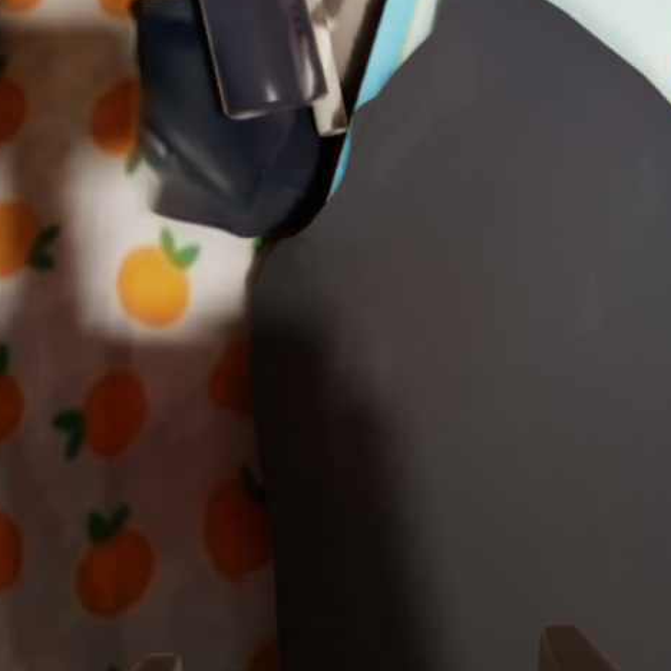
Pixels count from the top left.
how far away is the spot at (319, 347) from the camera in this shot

Its depth is about 253 millimetres.

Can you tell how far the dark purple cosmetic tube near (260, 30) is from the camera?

It's roughly 259 millimetres from the lens.

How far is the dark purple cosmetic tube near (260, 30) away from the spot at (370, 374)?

They're about 75 millimetres apart.

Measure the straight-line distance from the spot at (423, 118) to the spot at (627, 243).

Approximately 47 millimetres.

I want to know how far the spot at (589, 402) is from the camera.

Roughly 238 millimetres from the viewpoint.

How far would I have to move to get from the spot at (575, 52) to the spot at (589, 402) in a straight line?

Looks like 69 millimetres.

